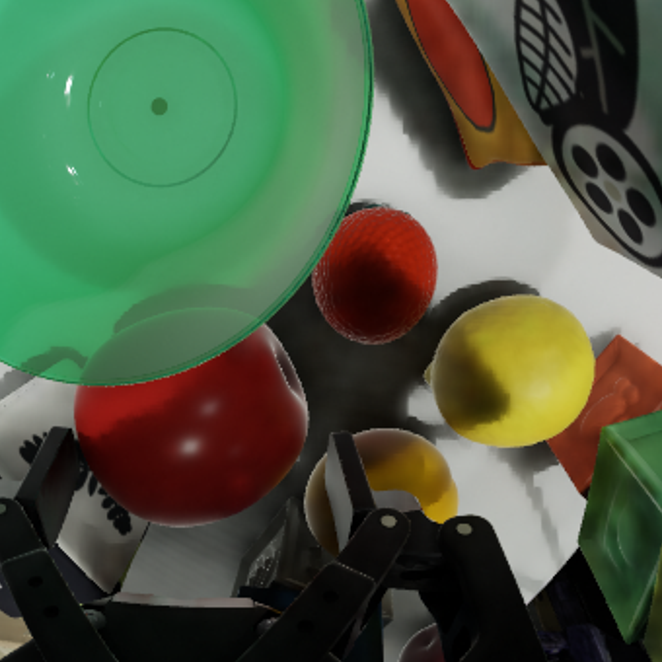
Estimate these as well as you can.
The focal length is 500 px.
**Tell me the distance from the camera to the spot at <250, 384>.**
about 142 millimetres

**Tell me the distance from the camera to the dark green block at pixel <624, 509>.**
about 140 millimetres

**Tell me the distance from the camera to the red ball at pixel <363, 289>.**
about 144 millimetres

